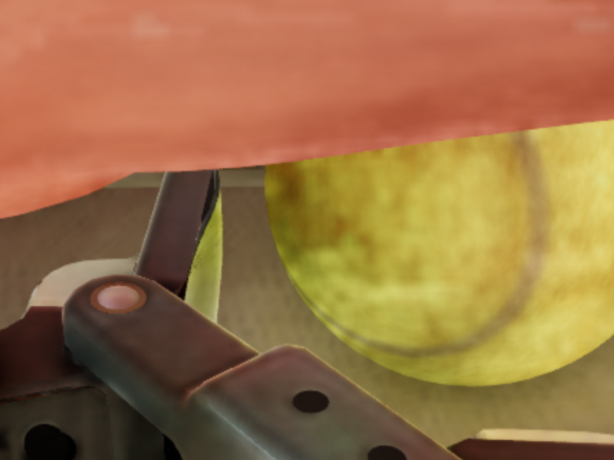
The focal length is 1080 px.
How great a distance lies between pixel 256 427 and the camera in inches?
3.47

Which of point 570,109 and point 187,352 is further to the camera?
point 187,352

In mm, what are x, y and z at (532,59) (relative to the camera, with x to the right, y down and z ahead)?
(14, -11, 70)

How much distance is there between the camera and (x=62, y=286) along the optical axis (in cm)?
12.5

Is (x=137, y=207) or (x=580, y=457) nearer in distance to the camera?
(x=580, y=457)

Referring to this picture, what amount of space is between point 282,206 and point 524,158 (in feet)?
0.12

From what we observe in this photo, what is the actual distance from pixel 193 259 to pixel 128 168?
1.66 inches

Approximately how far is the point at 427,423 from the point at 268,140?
104 mm

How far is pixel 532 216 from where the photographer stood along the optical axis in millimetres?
142

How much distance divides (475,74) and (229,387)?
1.42 inches

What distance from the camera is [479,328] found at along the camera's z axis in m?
0.15

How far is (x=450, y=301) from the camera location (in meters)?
0.15

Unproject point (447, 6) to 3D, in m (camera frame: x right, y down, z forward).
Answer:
(0.008, -0.013, 0.064)

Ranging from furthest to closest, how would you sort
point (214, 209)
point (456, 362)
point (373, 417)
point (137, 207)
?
point (137, 207) → point (456, 362) → point (214, 209) → point (373, 417)

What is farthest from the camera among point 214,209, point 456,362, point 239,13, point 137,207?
point 137,207

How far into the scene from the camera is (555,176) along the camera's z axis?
142 millimetres

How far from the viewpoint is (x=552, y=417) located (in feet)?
0.57

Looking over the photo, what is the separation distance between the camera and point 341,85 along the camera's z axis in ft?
0.23

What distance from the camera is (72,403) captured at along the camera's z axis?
10.9cm

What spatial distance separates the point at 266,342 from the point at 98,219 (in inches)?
1.92

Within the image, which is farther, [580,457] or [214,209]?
[214,209]

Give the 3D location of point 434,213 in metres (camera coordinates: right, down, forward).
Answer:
(0.017, -0.002, 0.143)

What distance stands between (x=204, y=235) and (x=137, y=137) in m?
0.06
